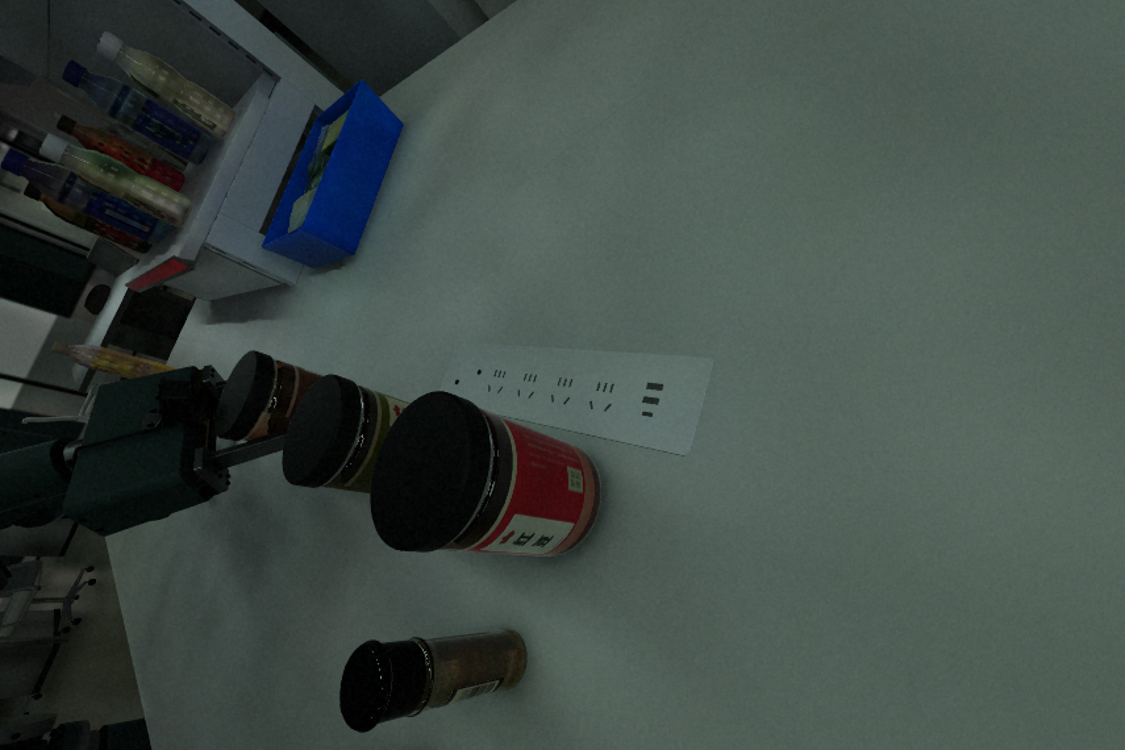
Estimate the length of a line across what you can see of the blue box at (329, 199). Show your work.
Real span ≈ 31.3 cm
Edge pixels: (302, 264), (374, 92)
Span in pixels = √((374 - 302)² + (264 - 92)²) = 186 px
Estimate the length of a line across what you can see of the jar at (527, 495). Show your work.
Real span ≈ 7.6 cm
Edge pixels: (512, 553), (545, 432)
Span in pixels = √((545 - 512)² + (553 - 432)²) = 125 px
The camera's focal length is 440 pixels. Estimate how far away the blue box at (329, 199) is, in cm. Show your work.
Depth = focal length × real span / span in pixels = 440 × 31.3 / 186 = 74.0 cm
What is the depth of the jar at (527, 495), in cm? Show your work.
Depth = focal length × real span / span in pixels = 440 × 7.6 / 125 = 26.8 cm
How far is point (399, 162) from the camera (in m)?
0.730
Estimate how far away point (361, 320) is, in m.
0.631
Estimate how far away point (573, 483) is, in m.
0.273
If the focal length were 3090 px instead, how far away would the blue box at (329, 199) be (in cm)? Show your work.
Depth = focal length × real span / span in pixels = 3090 × 31.3 / 186 = 520.0 cm
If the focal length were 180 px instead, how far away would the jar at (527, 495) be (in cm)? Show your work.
Depth = focal length × real span / span in pixels = 180 × 7.6 / 125 = 10.9 cm
